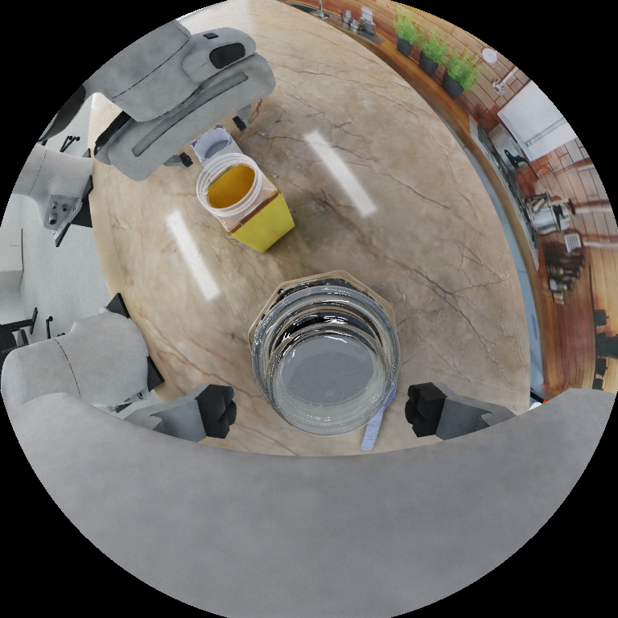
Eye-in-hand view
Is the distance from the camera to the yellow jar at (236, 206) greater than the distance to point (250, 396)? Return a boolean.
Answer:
False
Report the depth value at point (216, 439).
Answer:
30.1 centimetres.
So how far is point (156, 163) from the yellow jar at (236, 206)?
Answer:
16.5 centimetres.
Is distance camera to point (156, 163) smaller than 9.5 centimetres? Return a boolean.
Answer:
False
